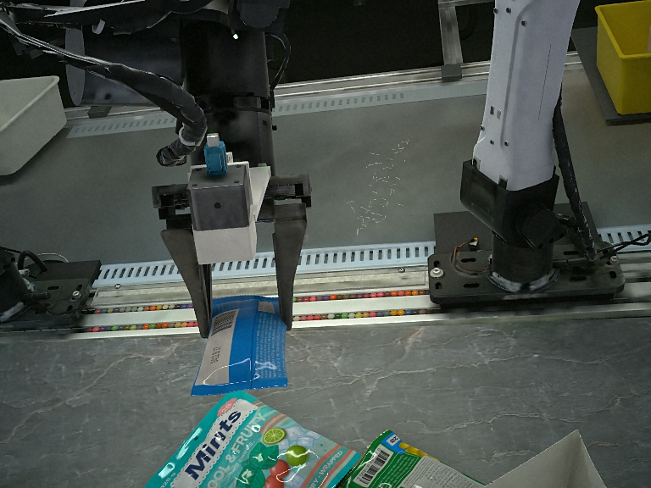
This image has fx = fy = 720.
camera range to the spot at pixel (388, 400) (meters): 0.700
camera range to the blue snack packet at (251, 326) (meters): 0.461
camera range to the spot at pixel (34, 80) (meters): 1.210
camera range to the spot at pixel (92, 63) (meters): 0.355
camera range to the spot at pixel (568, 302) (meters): 0.771
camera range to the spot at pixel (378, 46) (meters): 1.931
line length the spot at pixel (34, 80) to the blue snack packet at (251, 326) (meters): 0.929
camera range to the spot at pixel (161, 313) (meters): 0.851
